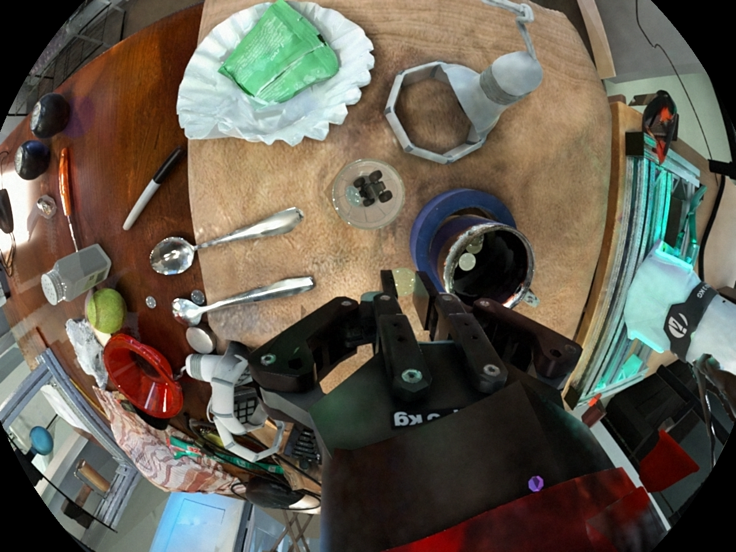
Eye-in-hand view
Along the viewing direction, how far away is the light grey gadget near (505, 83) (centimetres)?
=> 11.2 centimetres.
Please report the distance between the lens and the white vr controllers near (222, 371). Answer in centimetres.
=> 24.7 centimetres.
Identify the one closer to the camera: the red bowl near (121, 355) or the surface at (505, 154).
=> The surface at (505, 154).
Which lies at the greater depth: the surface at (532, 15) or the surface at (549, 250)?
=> The surface at (549, 250).
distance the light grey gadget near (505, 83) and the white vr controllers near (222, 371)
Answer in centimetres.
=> 33.9 centimetres.
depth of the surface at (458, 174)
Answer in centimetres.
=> 23.7 centimetres.
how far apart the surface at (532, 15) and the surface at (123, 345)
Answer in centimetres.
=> 49.9 centimetres.
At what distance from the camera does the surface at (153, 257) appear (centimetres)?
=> 24.8 centimetres.
